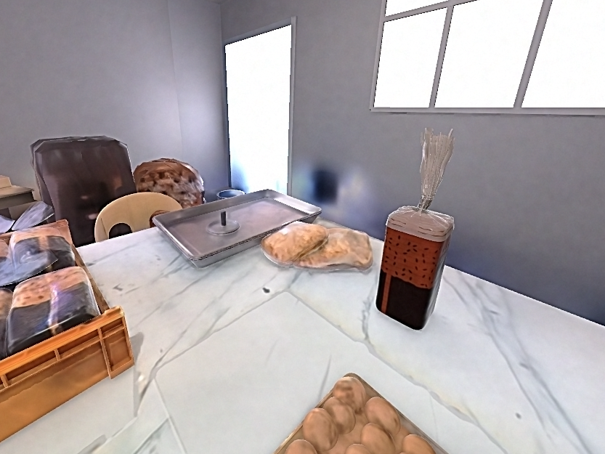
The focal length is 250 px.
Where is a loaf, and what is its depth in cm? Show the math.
Position in the image: (400, 292)
Opposite edges: (396, 320), (442, 131)
Span in pixels = sqrt((442 - 396)^2 + (320 - 131)^2) = 195 px
True span: about 41.1 cm
Distance = focal length * true span / span in pixels = 250 * 41.1 / 195 = 52.7 cm
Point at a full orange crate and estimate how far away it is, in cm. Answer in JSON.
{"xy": [51, 373], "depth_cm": 38.5}
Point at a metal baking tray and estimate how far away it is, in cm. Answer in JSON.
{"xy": [229, 252], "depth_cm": 79.9}
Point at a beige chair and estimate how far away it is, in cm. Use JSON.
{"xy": [130, 214], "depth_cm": 110.1}
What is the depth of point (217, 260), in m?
0.784
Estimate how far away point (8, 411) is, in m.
0.357
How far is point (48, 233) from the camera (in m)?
0.676
